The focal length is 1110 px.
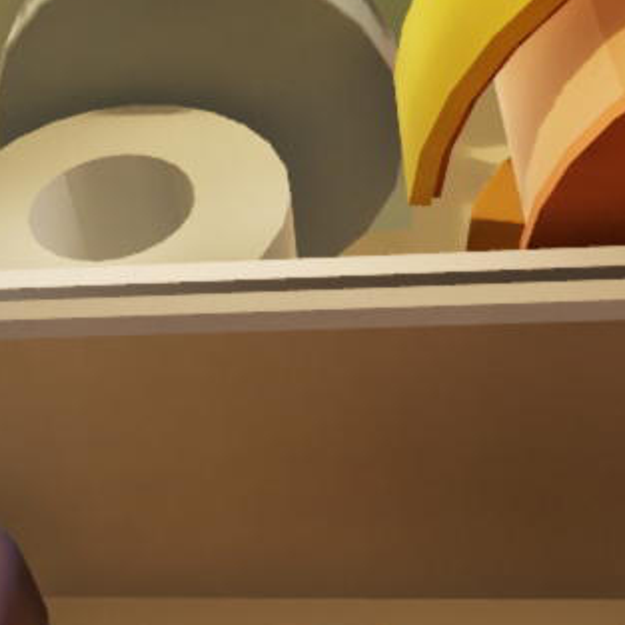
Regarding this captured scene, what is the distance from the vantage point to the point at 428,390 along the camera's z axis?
11.9cm

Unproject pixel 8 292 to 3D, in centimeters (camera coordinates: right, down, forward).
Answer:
(-3.2, -0.2, 11.6)

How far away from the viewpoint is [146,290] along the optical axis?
0.116 meters

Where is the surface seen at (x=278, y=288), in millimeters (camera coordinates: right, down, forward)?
(-4, -2, 115)

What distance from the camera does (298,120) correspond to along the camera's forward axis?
6.37 inches

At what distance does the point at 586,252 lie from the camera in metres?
0.114

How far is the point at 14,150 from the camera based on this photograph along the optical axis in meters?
0.154

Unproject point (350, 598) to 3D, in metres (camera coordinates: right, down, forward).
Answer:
(0.005, 0.037, 0.146)

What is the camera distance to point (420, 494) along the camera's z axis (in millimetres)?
131

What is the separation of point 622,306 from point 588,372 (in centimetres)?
1.0

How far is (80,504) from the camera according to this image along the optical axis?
134mm

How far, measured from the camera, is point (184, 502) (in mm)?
133

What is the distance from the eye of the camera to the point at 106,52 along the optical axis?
0.506ft
